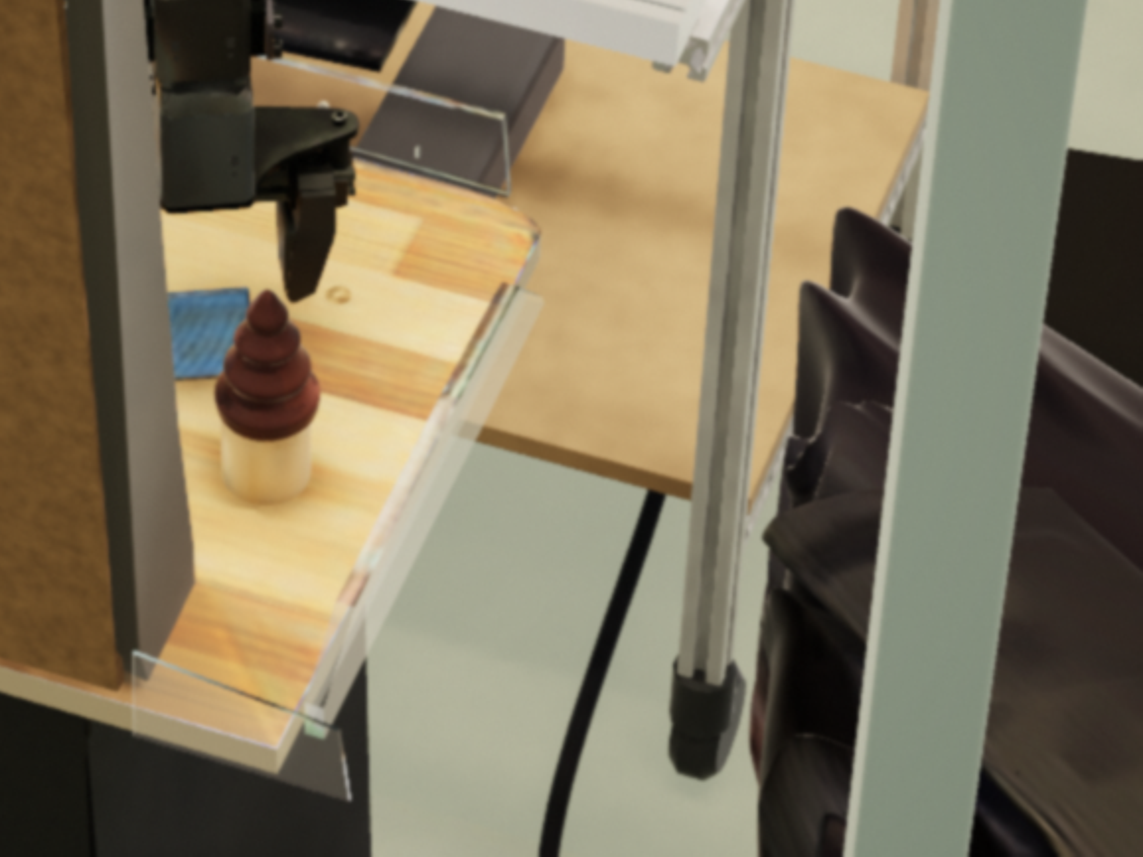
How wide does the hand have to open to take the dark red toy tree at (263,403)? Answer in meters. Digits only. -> 0.03
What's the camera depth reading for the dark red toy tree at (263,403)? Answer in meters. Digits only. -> 1.54
